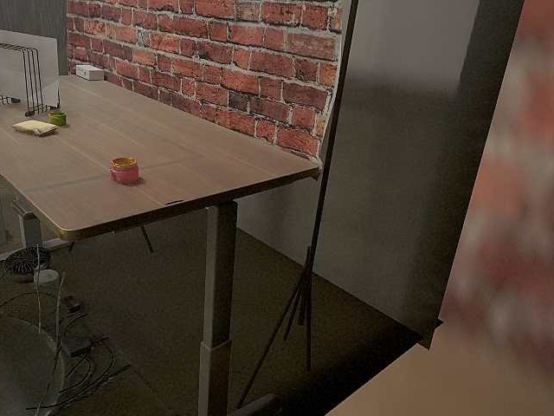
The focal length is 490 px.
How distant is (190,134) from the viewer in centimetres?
156.9

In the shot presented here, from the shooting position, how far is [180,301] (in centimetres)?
221.1

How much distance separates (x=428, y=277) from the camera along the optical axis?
205.9 centimetres

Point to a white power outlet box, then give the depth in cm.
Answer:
[93, 74], 219.2 cm

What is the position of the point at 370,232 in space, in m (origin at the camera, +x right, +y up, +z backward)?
(0.422, -0.111, -2.222)

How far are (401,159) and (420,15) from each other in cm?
54.7

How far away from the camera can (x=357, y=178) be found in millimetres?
2211

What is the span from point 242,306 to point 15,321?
3.077 feet

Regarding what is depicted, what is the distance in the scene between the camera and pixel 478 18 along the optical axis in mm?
1685

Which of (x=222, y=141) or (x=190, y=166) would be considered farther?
(x=222, y=141)

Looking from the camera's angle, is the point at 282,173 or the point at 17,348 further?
the point at 17,348

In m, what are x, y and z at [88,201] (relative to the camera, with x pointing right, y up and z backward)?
(-0.403, 0.014, -1.048)

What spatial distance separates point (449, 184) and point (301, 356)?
883mm

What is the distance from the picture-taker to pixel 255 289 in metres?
2.356

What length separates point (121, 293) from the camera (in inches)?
87.51

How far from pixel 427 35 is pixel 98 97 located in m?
1.274

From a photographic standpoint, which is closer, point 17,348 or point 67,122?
point 67,122

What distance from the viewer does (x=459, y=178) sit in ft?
6.112
